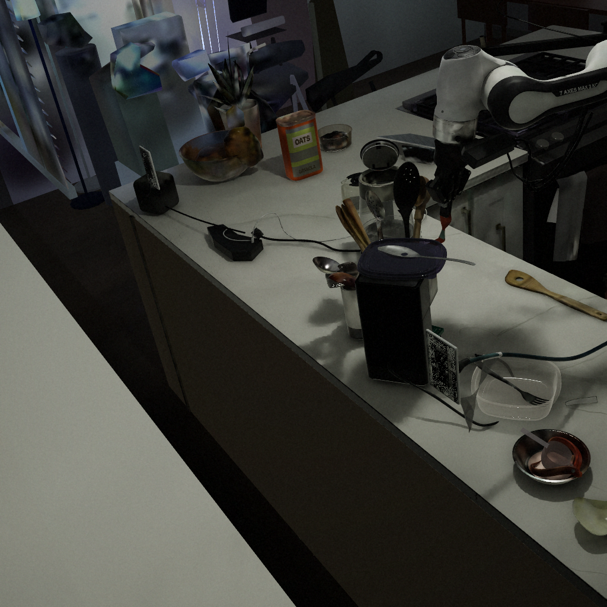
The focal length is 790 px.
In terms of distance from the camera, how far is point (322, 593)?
238.3 cm

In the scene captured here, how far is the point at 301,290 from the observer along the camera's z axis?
2100 millimetres

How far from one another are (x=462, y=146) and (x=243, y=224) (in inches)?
40.48

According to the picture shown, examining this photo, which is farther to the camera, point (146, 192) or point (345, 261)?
point (146, 192)

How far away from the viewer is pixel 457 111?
61.32 inches

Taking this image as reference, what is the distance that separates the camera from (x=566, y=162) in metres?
1.693

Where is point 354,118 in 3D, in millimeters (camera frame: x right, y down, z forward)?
(202, -726, 3116)

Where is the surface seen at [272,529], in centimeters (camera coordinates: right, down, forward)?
(-10.3, 74.7, 262.0)

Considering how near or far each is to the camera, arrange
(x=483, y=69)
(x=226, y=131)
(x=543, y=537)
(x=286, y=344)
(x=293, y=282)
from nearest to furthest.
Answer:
(x=543, y=537) < (x=483, y=69) < (x=286, y=344) < (x=293, y=282) < (x=226, y=131)

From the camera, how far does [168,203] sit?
8.621 ft

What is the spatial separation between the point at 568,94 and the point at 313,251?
939 millimetres

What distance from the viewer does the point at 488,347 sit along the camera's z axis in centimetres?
177.5

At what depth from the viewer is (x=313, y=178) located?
2.698 meters

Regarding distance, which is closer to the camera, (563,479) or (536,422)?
(563,479)

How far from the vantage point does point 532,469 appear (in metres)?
1.430

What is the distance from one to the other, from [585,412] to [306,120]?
143.7 cm

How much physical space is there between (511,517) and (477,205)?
4.700 feet
